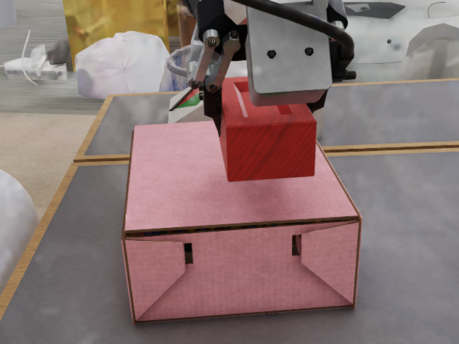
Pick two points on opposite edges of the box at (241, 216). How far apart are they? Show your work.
True span ≈ 18.3 cm
Edge pixels: (122, 226), (357, 208)
Apparent span = √((357 - 122)² + (226 - 208)²) = 236 px
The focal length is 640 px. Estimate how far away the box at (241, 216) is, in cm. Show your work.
Depth = focal length · true span / apparent span = 640 · 18.3 / 236 = 49.6 cm
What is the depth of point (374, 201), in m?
0.691
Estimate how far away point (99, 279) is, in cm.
59.3
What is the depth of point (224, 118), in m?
0.448
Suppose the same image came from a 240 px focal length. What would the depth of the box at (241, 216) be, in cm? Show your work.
Depth = focal length · true span / apparent span = 240 · 18.3 / 236 = 18.6 cm
